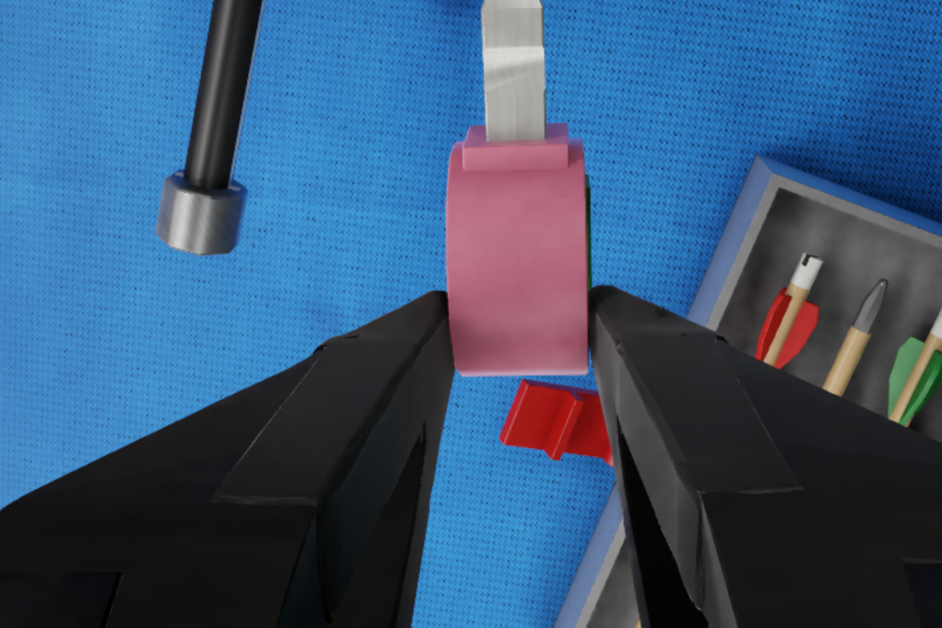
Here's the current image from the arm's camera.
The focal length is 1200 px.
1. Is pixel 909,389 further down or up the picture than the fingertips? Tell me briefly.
In the picture, pixel 909,389 appears further down.
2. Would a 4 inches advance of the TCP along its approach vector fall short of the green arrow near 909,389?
yep
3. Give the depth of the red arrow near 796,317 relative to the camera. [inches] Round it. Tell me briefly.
Somewhere near 17 inches.
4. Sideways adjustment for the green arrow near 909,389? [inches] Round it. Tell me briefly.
Estimate: 6 inches right.
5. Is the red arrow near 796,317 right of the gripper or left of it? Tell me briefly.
Hmm, right.
